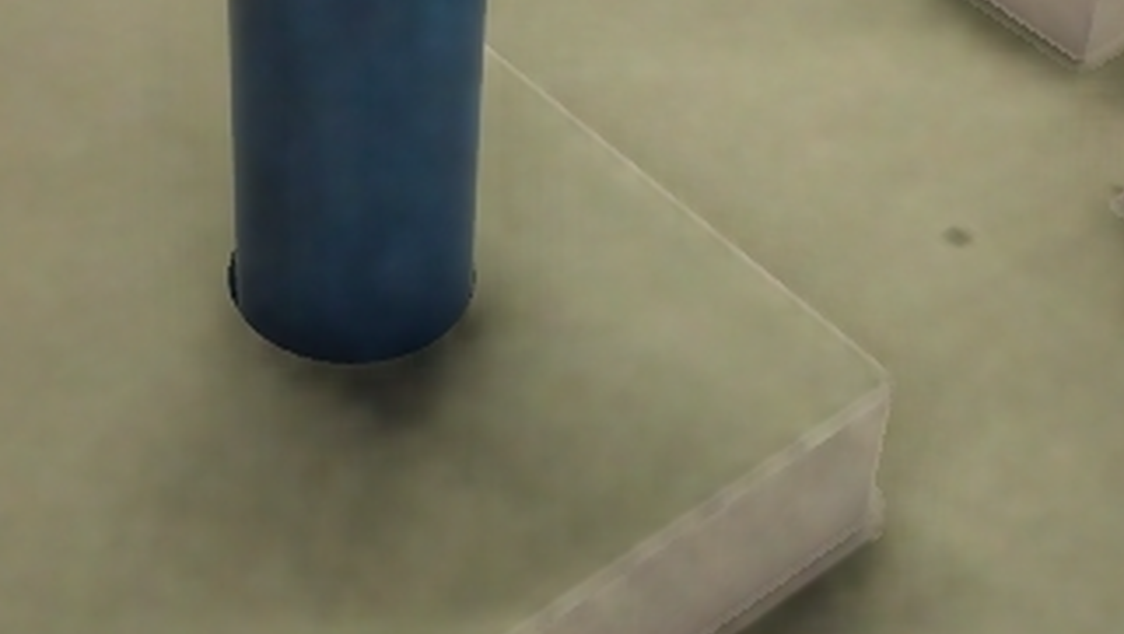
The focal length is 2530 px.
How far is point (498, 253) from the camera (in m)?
0.18
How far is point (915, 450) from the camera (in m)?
0.18
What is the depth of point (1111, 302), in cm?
19.7
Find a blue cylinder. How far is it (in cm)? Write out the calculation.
Pixel: (313, 194)
Opposite edges: (228, 70), (482, 70)
Apparent span = 482 - 228 = 254 px
Real span ~ 1.6 cm
Depth = focal length * real span / apparent span = 2530 * 1.6 / 254 = 15.9 cm
